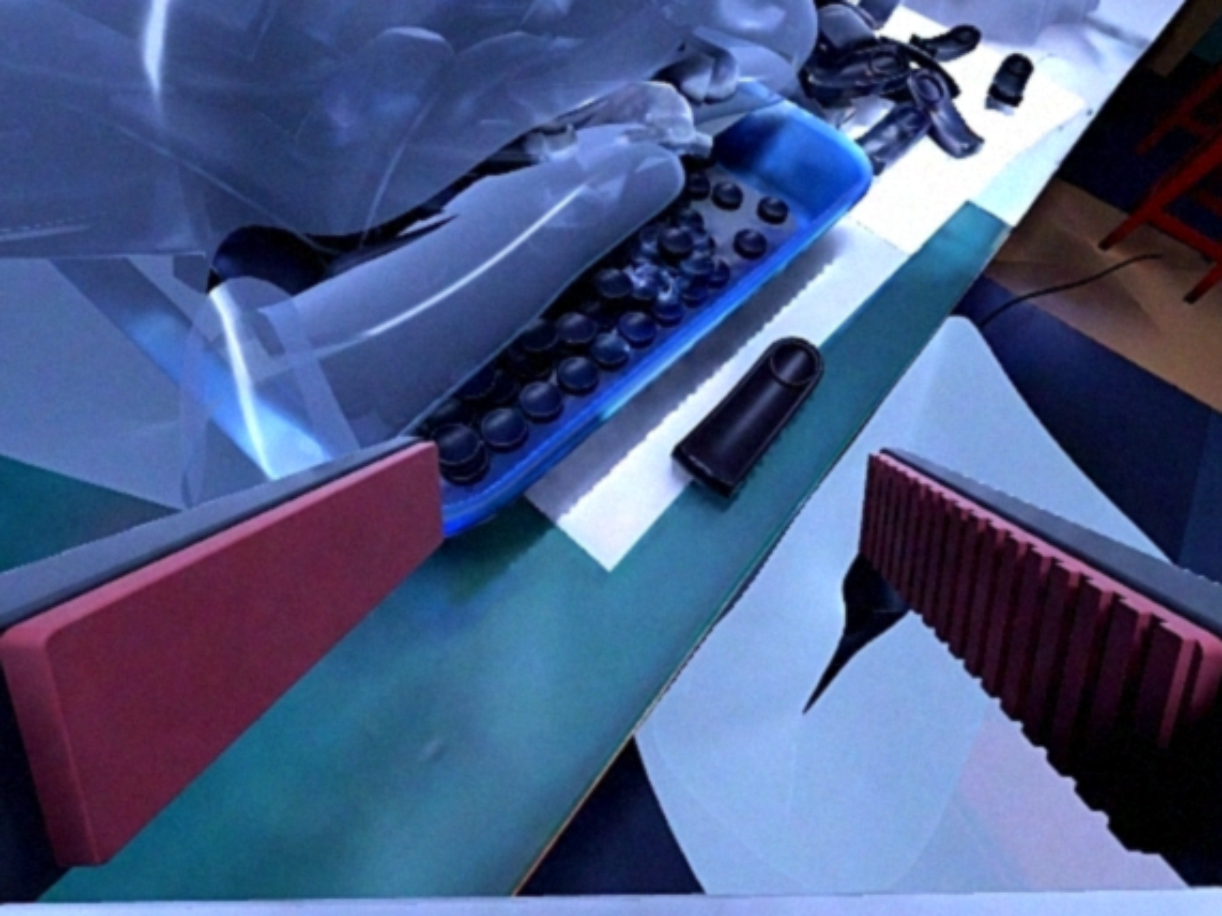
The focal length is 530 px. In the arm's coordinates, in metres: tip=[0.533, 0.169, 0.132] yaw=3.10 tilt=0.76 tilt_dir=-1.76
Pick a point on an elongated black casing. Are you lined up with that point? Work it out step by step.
Elongated black casing: pixel (782, 375)
Spot straight below the gripper: (629, 563)
Error right in the image ~ 0.058 m
Error up in the image ~ 0.079 m
Image right, in the arm's axes = (cos(yaw), sin(yaw)) = (cos(3.10), sin(3.10)) = (-0.999, 0.042)
Image up, in the arm's axes = (-sin(yaw), cos(yaw)) = (-0.042, -0.999)
Move = error right * image right + error up * image up = 0.058 * (-0.999, 0.042) + 0.079 * (-0.042, -0.999) = (-0.061, -0.076) m
New position = tip + move = (0.533, 0.169) + (-0.061, -0.076) = (0.472, 0.093) m
Distance to move = sqrt((-0.061)**2 + (-0.076)**2) = 0.097 m
Lined up (within 0.02 m)? 0.097 >= 0.02, so no
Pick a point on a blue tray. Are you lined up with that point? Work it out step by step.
Blue tray: pixel (790, 174)
Spot straight below the gripper: (629, 563)
Error right in the image ~ 0.073 m
Error up in the image ~ 0.210 m
Image right, in the arm's axes = (cos(yaw), sin(yaw)) = (cos(3.10), sin(3.10)) = (-0.999, 0.042)
Image up, in the arm's axes = (-sin(yaw), cos(yaw)) = (-0.042, -0.999)
Move = error right * image right + error up * image up = 0.073 * (-0.999, 0.042) + 0.210 * (-0.042, -0.999) = (-0.082, -0.207) m
New position = tip + move = (0.533, 0.169) + (-0.082, -0.207) = (0.451, -0.038) m
Distance to move = sqrt((-0.082)**2 + (-0.207)**2) = 0.223 m
Lined up (within 0.02 m)? 0.223 >= 0.02, so no
